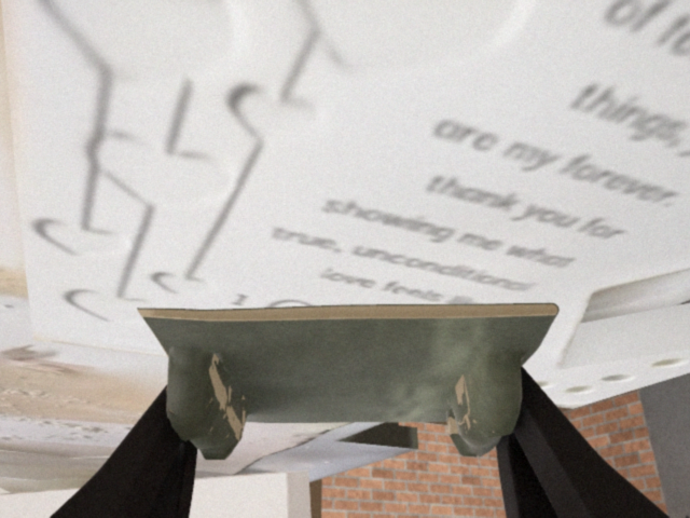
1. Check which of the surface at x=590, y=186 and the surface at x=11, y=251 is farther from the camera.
the surface at x=11, y=251
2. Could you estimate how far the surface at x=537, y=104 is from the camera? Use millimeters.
approximately 107 mm
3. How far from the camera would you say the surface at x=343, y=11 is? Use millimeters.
approximately 89 mm
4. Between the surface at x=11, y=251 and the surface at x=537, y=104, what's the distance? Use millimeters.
approximately 170 mm
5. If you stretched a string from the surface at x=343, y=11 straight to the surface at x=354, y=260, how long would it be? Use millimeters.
approximately 80 mm
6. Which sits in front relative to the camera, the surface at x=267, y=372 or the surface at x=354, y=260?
the surface at x=267, y=372
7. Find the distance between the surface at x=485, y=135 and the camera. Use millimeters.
approximately 115 mm
